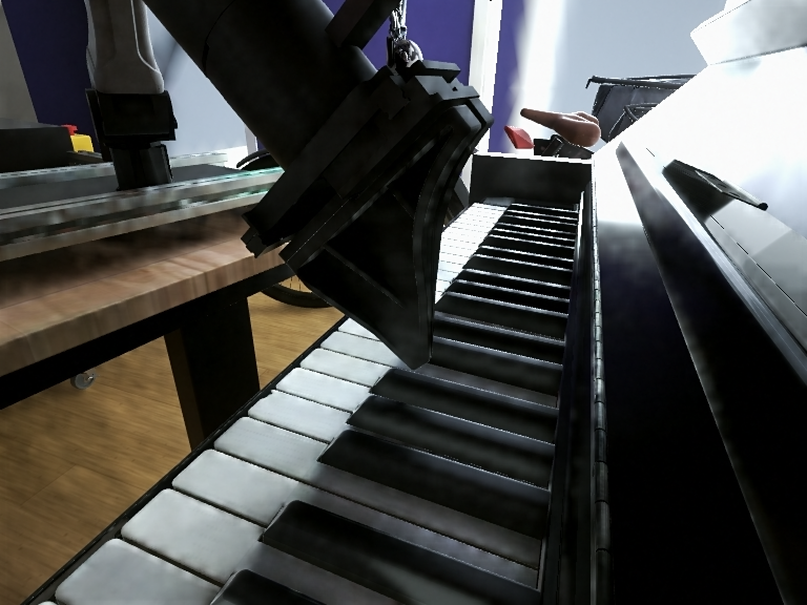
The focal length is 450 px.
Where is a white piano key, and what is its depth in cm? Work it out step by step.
Pixel: (299, 462)
Opposite edges: (226, 430), (540, 547)
Size in pixels = √((540 − 226)² + (547 − 430)²) = 335 px
True size ≈ 14.2 cm
Distance from the camera = focal length × true size ÷ size in pixels = 450 × 14.2 ÷ 335 = 19.1 cm
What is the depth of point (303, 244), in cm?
19.3
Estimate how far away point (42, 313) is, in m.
0.412
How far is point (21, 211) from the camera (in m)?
0.433
